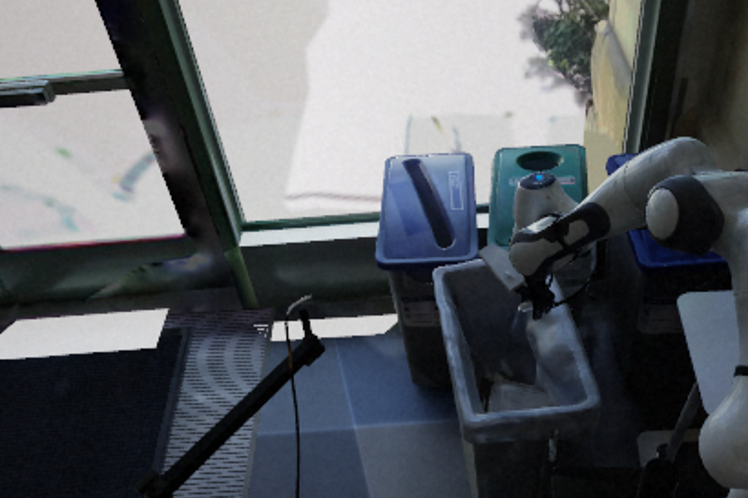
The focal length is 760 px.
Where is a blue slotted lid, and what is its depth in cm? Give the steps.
Location: (449, 183)
Edge pixels: (379, 214), (476, 208)
Size in pixels = √((476 - 379)² + (214 - 208)²) = 97 px
Actual size ≈ 28.4 cm
Depth = focal length × actual size / size in pixels = 760 × 28.4 / 97 = 222.5 cm
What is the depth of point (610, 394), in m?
2.494
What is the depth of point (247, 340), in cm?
278.4
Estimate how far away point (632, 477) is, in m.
1.378
